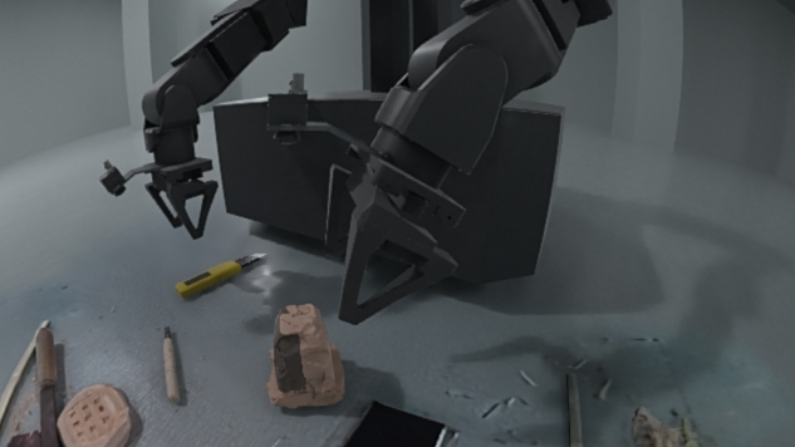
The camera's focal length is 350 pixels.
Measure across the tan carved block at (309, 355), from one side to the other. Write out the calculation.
True span ≈ 7.1 cm
Edge pixels: (270, 358), (340, 353)
Span in the image = √((340 − 270)² + (358 − 353)²) = 70 px
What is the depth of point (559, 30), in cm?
20.3
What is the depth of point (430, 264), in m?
0.197
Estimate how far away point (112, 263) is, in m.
0.573
